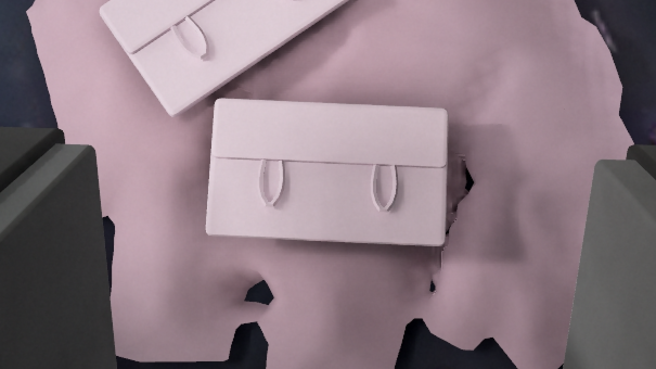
Is point 484,54 more distant from the camera than 0.072 m? Answer yes or no.
=> yes
How long would a straight line from point 484,54 to point 569,309 be? Tell me briefly.
=> Just about 0.042 m.
How far into the scene is point 153,89, counting from the camera? Tell me briefly.
=> 0.111 m.
how far away is point 127,240 from the camera in this shot
Answer in a sentence.
=> It's 0.121 m away.
Work out how far point 569,309 is from the camera's viewpoint. Tell me briefly.
=> Roughly 0.118 m from the viewpoint.
Work out how far point 313,105 is from the camera's viewpoint. Answer in a sentence.
=> I'd say 0.109 m.
How far is point 364,4 from where the picture was taken? Tell me briefly.
=> Estimated at 0.116 m.
